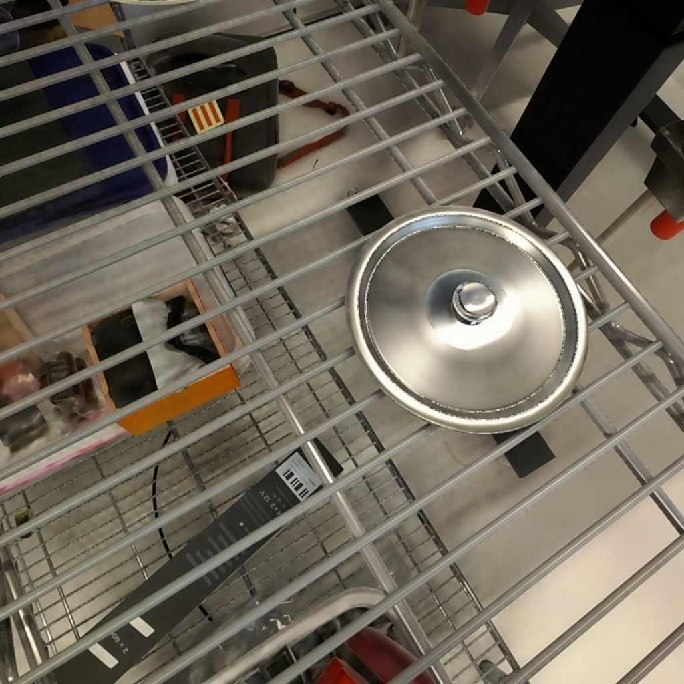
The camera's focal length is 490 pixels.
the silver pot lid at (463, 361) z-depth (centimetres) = 18.5
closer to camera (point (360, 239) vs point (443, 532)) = point (360, 239)
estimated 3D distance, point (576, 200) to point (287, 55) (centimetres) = 78.9
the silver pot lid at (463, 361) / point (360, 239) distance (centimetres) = 6.7
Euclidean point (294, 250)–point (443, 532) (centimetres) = 61.5
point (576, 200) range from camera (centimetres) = 112.6
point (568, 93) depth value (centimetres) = 44.0
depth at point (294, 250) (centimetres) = 101.7
